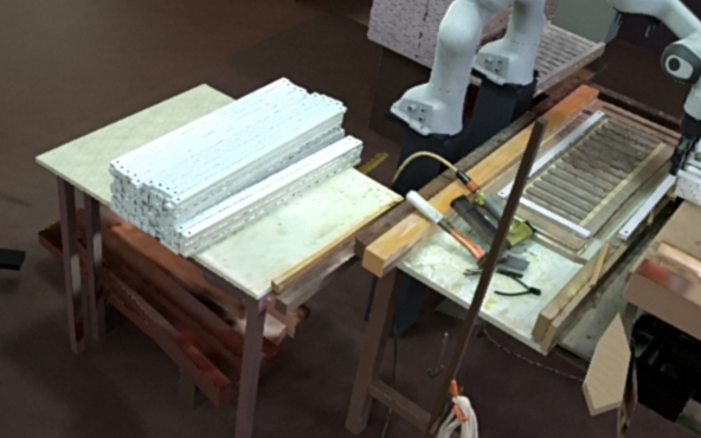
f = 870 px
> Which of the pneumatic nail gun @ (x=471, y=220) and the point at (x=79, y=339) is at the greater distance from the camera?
The point at (x=79, y=339)
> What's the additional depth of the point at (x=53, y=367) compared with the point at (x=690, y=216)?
0.59 meters
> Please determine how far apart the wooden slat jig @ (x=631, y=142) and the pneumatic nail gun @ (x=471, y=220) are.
0.77 meters
